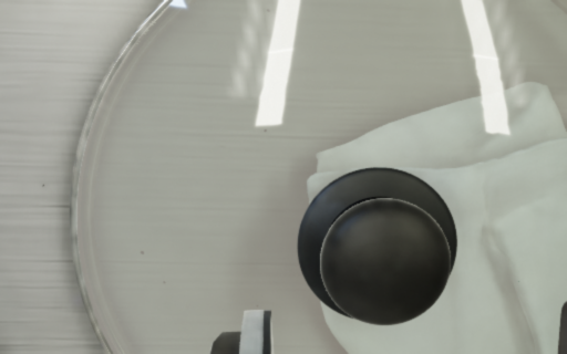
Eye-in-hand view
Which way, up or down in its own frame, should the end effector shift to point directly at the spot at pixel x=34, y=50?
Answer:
It's up in the gripper's frame.
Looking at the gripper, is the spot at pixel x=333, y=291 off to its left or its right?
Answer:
Left, that's it.
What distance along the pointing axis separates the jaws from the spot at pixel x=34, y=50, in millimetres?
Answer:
Around 114 mm to go.
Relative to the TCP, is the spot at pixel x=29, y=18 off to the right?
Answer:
nope
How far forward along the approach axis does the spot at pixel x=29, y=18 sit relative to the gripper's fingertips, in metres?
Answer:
Close to 0.114 m.
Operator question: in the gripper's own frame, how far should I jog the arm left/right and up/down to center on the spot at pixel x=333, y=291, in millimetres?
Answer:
It's 14 mm to the left and 13 mm down.
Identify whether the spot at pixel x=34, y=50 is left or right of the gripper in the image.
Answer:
Left, that's it.
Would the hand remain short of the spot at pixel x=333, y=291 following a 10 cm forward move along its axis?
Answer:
nope
